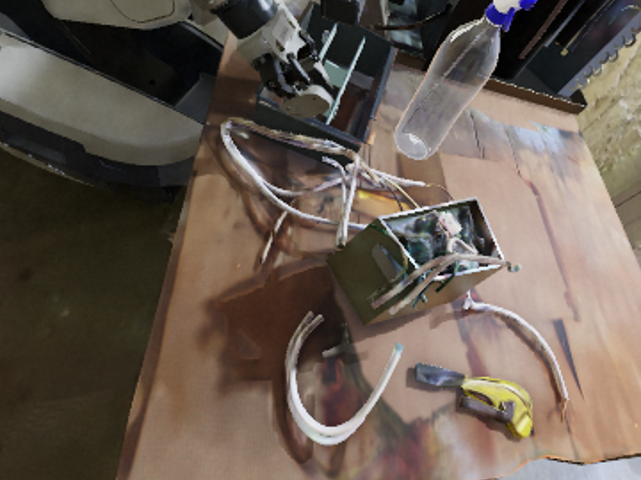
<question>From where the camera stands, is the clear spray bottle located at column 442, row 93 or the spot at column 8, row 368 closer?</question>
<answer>clear spray bottle located at column 442, row 93</answer>
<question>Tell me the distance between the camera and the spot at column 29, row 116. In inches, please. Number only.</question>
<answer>40.1</answer>
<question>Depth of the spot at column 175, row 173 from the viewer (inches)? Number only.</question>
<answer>45.9</answer>
